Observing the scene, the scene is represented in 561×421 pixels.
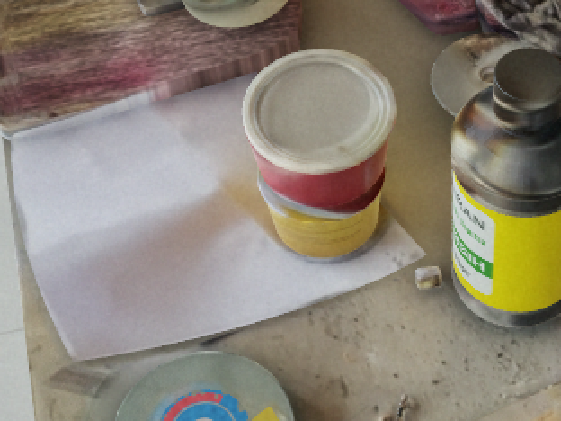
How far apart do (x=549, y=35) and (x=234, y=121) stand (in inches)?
10.53

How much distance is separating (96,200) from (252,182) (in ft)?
0.413

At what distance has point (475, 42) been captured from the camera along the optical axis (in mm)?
1125

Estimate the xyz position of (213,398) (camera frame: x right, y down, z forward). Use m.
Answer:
(-0.047, 0.132, 0.979)

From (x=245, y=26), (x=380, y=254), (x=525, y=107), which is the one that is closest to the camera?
(x=525, y=107)

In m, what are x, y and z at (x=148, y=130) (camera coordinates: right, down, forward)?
(-0.110, -0.066, 1.143)

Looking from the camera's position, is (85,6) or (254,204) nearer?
(254,204)

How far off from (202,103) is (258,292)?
0.636ft

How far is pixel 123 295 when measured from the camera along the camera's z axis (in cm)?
105.3

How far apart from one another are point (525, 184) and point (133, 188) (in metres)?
0.369

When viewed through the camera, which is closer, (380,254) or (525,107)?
(525,107)

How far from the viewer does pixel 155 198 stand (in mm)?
1103

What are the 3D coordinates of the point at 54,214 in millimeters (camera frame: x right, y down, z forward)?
(-179, 3, 1101)

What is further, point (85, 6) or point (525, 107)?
point (85, 6)

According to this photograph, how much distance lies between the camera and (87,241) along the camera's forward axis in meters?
1.084

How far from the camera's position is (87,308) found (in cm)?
105.0

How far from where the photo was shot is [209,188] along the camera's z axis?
3.622 feet

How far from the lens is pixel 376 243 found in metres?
1.059

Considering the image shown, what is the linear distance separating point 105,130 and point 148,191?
7.6cm

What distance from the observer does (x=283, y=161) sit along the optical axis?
95.7cm

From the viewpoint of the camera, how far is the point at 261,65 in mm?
1165

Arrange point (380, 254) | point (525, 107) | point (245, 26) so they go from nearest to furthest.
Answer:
point (525, 107) < point (380, 254) < point (245, 26)

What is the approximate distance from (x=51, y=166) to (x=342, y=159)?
0.945 feet
